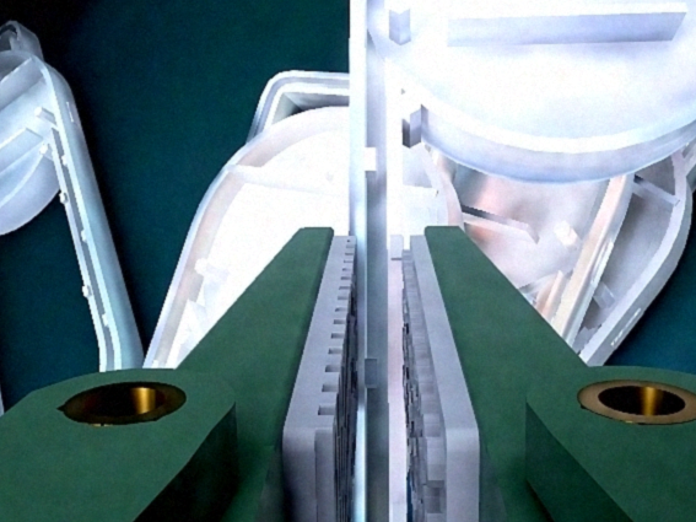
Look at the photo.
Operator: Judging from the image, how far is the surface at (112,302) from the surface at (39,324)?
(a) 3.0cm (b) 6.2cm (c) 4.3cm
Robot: c
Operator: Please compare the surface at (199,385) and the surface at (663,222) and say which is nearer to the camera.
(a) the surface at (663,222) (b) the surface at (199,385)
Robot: b
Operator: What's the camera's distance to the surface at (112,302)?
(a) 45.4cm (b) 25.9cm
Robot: b
